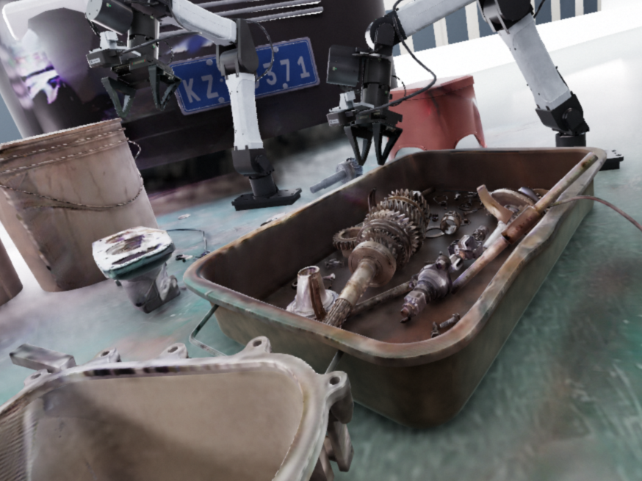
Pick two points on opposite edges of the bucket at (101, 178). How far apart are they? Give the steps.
Actual size ≈ 32.1 cm
Edge pixels: (44, 134), (80, 287)
Apparent size = sqrt((80 - 44)^2 + (287 - 134)^2) = 157 px
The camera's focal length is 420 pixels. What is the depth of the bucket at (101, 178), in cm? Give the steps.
Distance from the camera = focal length * actual size / apparent size = 420 * 32.1 / 157 = 85.9 cm
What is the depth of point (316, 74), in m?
1.429
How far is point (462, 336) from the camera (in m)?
0.344
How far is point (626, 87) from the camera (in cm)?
174.5
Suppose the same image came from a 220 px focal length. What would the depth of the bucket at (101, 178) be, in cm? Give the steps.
Distance from the camera = focal length * actual size / apparent size = 220 * 32.1 / 157 = 45.0 cm
